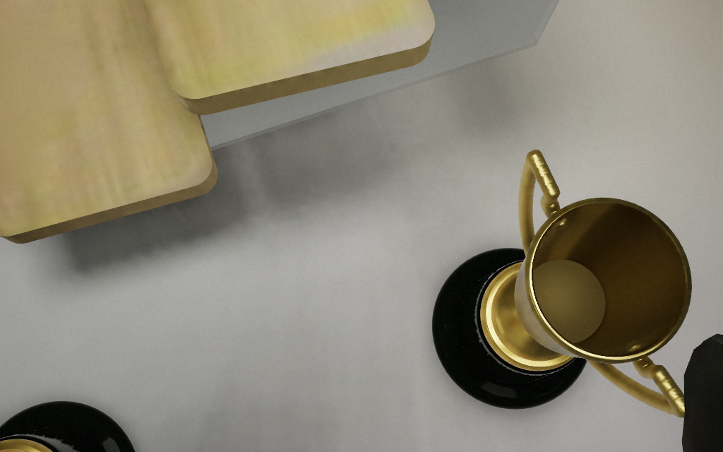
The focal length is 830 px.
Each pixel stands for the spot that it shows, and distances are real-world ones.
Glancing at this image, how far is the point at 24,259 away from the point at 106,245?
0.98 inches

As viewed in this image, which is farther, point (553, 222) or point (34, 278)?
point (34, 278)

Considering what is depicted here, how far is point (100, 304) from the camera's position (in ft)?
0.818

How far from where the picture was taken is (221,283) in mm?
251

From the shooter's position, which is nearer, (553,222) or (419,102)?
(553,222)

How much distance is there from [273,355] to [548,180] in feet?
0.379

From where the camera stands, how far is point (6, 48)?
0.209 metres

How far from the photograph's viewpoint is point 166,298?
0.250 meters

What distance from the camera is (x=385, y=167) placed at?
26.0cm

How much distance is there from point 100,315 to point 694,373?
209mm

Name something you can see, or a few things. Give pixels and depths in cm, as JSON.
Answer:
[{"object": "gold trophy", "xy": [512, 323], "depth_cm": 21.1}]

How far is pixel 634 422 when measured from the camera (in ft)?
0.802

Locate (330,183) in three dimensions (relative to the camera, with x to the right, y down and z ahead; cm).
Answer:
(-1.0, -1.3, 25.9)

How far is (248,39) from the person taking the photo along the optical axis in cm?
16.2

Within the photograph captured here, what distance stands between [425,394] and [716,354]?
0.184m

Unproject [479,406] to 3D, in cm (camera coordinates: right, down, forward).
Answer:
(3.5, 5.3, 24.5)

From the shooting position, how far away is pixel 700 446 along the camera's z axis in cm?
6.9

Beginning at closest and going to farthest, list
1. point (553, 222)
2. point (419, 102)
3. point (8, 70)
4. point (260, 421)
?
point (553, 222) → point (8, 70) → point (260, 421) → point (419, 102)
